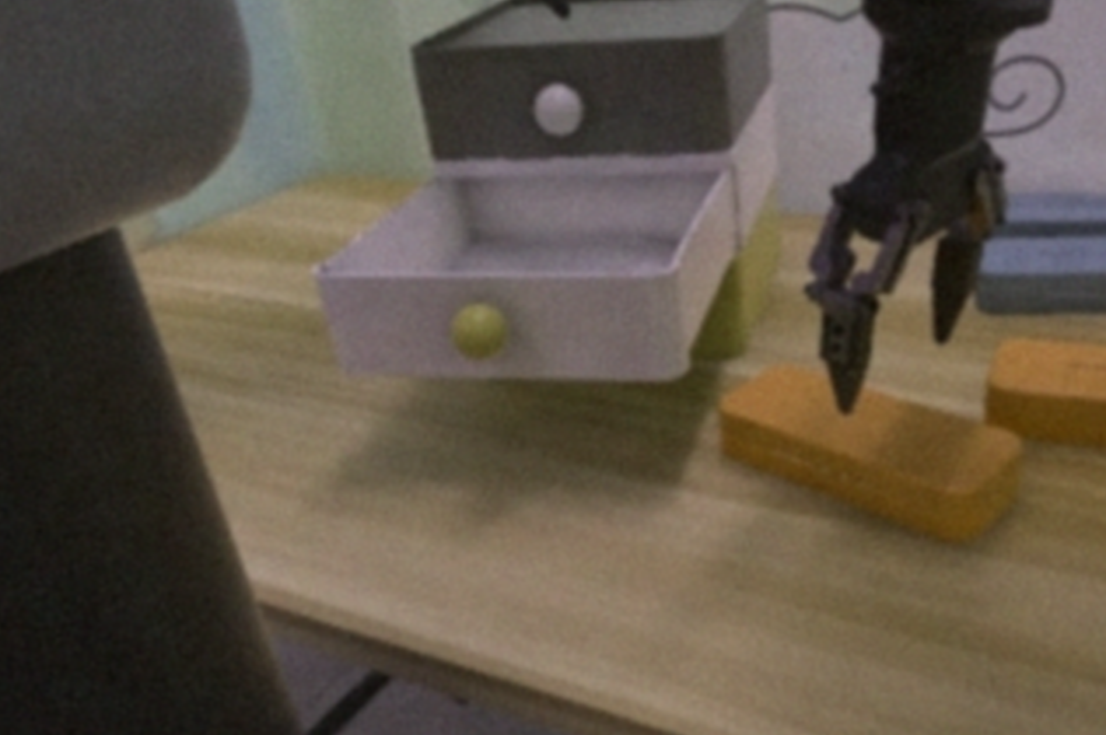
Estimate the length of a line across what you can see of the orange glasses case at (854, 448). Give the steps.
Physical size ≈ 16.9 cm
Edges: (717, 406), (1014, 498)
Size in the image = √((1014 - 717)² + (498 - 406)²) = 311 px
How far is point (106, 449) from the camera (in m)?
0.30
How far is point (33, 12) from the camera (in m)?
0.23
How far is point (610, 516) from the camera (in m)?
0.59
